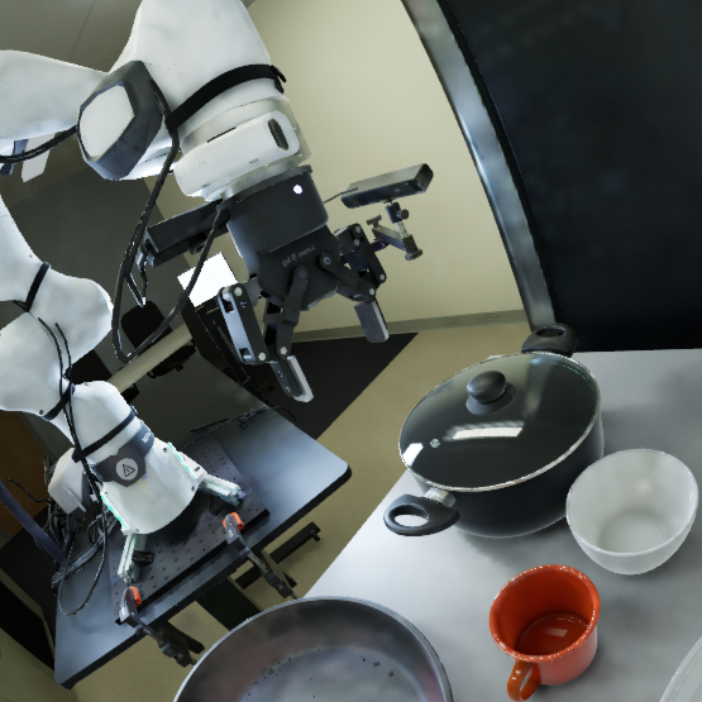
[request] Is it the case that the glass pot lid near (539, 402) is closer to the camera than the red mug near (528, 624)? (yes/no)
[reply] No.
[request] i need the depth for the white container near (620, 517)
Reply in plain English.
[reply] The white container near (620, 517) sits 405 mm from the camera.
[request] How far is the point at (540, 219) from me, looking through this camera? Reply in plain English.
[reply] Measured from the camera, the point at (540, 219) is 698 mm away.
